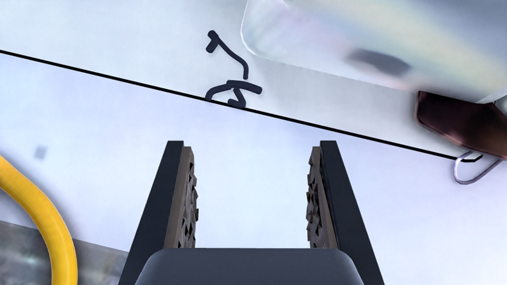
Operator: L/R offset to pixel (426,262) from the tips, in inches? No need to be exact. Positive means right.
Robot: +3
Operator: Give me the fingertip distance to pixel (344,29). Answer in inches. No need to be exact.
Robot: 3
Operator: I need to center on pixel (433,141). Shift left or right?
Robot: right
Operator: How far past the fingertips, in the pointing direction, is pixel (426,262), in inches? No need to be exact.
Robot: 3
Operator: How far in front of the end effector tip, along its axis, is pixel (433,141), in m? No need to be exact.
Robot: 0.11
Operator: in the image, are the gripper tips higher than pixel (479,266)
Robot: yes
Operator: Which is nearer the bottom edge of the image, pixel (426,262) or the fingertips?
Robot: pixel (426,262)
